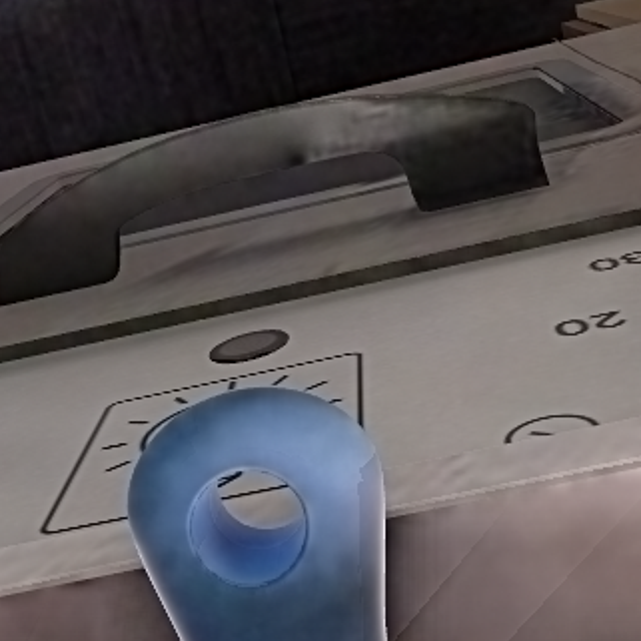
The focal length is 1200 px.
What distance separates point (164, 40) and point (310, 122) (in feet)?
1.67

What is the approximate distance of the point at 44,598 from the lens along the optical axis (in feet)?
0.39

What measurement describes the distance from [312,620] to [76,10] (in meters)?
0.68

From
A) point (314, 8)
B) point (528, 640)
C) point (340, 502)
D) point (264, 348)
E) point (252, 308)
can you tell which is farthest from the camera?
point (314, 8)

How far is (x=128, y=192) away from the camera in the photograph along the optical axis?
0.26 m

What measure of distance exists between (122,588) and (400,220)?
146mm

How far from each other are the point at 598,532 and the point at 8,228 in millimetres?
301

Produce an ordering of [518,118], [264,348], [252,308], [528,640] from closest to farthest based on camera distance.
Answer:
[528,640] < [264,348] < [252,308] < [518,118]

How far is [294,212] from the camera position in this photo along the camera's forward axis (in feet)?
0.94

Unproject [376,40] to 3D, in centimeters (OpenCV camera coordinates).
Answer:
(3.4, -17.1, 72.7)

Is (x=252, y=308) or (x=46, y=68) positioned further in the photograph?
(x=46, y=68)

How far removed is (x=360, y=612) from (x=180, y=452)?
0.02 meters

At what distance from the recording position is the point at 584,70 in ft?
1.30

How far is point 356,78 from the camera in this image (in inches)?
28.91

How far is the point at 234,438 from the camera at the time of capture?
0.327ft

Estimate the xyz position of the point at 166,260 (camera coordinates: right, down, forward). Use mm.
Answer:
(-35, -14, 269)

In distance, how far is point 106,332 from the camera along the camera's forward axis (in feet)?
0.74

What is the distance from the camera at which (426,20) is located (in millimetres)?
723

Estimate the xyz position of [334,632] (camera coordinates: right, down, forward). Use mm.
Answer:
(1, 26, 100)

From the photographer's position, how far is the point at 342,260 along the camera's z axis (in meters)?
0.23

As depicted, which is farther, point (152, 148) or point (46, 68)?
point (46, 68)
